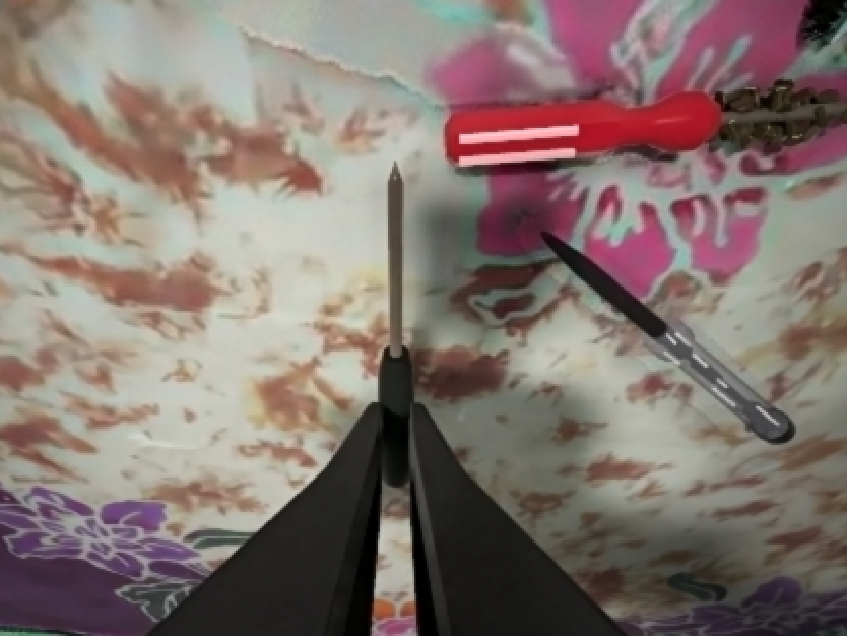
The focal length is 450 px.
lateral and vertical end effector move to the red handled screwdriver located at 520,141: right: 3 centimeters, then up: 6 centimeters
